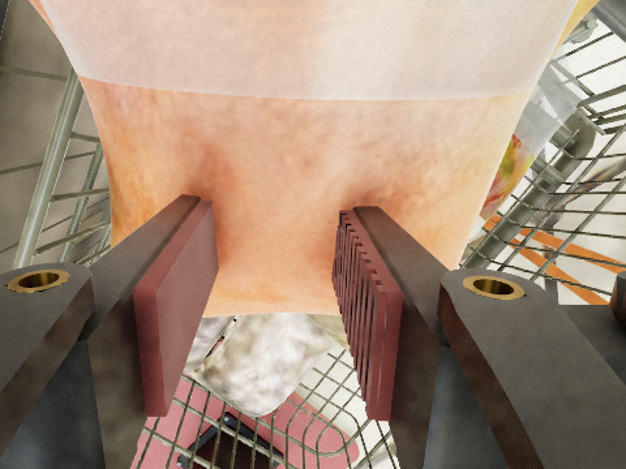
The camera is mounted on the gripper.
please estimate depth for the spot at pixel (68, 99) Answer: 16 cm.
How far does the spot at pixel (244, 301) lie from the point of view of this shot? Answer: 13 cm.
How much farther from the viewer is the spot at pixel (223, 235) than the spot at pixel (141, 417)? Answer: 5 cm.
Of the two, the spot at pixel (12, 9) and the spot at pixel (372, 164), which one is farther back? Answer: The spot at pixel (12, 9).
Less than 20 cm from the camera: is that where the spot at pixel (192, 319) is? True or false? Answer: True.
